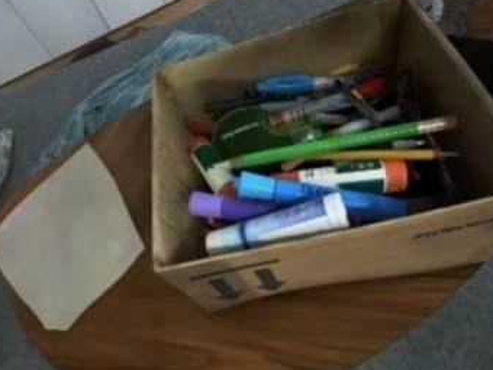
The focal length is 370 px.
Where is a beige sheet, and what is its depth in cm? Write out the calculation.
Location: (54, 279)
Edge pixels: (16, 290), (121, 195)
Size in pixels = sqrt((121 - 16)^2 + (290 - 195)^2) = 142 px
Real size: about 14.4 cm
Distance from the camera = focal length * real size / size in pixels = 370 * 14.4 / 142 = 37.5 cm
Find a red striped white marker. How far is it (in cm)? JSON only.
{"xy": [315, 106], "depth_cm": 33.3}
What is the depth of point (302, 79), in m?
0.34
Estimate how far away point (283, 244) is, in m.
0.22
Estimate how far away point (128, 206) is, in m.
0.41
